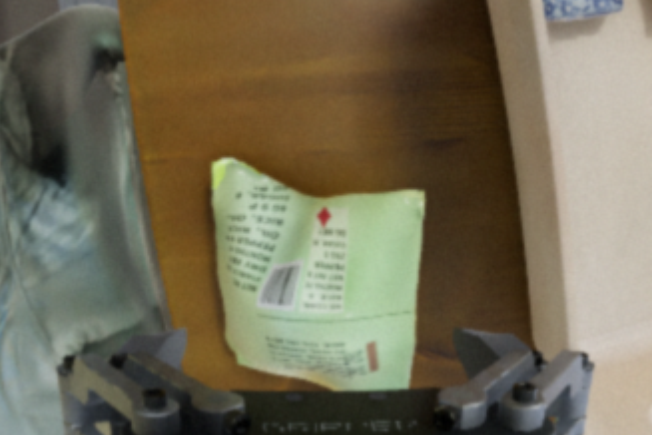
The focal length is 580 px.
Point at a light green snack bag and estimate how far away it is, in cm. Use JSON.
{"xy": [339, 306], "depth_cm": 23.9}
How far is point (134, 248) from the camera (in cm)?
31.8
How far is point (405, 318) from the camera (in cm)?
24.8
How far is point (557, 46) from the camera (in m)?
0.288
